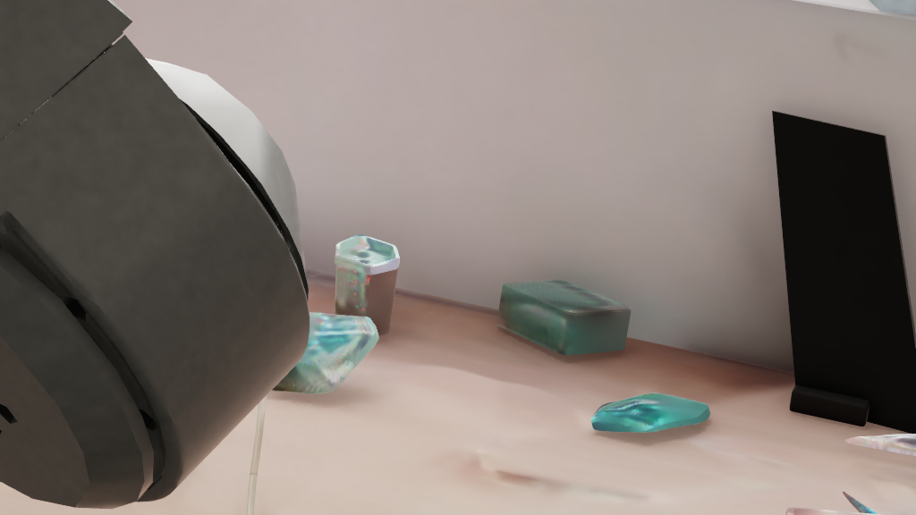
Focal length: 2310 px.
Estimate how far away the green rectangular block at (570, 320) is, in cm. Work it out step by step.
Real size ≈ 8.2 cm
Edge pixels: (500, 293), (625, 342)
Size in the image = √((625 − 500)² + (342 − 293)²) = 134 px
Distance from the camera = focal length × real size / size in the image = 2310 × 8.2 / 134 = 141.4 cm
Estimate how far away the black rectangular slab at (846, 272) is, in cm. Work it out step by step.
Real size ≈ 17.4 cm
Edge pixels: (837, 124), (856, 425)
Size in the image = √((856 − 837)² + (425 − 124)²) = 302 px
Distance from the camera = focal length × real size / size in the image = 2310 × 17.4 / 302 = 133.1 cm
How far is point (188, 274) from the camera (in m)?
0.582
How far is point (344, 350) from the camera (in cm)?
130.6
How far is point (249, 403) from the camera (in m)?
0.619
